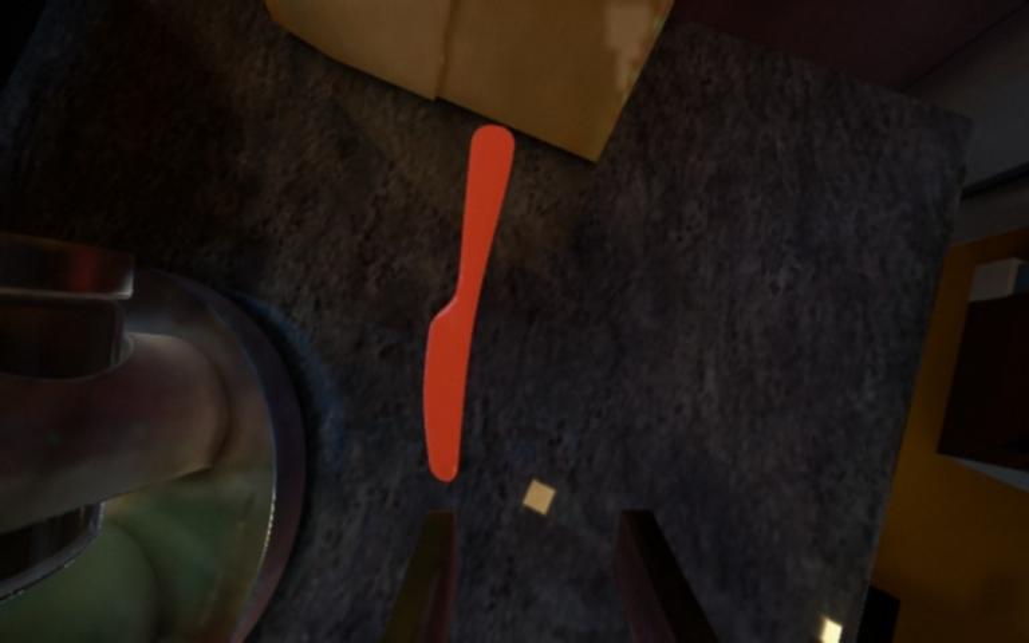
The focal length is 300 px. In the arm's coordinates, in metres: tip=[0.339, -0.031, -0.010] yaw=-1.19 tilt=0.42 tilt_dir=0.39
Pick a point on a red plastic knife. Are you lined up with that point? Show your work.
Red plastic knife: pixel (450, 385)
Spot straight below the gripper: (527, 461)
Error right in the picture ~ -0.035 m
Error up in the picture ~ 0.033 m
Picture right, in the arm's axes = (cos(yaw), sin(yaw)) = (cos(-1.19), sin(-1.19)) = (0.372, -0.928)
Picture up, in the arm's axes = (-sin(yaw), cos(yaw)) = (0.928, 0.372)
Move = error right * picture right + error up * picture up = -0.035 * (0.372, -0.928) + 0.033 * (0.928, 0.372) = (0.018, 0.045) m
New position = tip + move = (0.339, -0.031) + (0.018, 0.045) = (0.357, 0.014) m
Length of the move = sqrt(0.018**2 + 0.045**2) = 0.048 m
Lined up (within 0.02 m)? 0.048 >= 0.02, so no
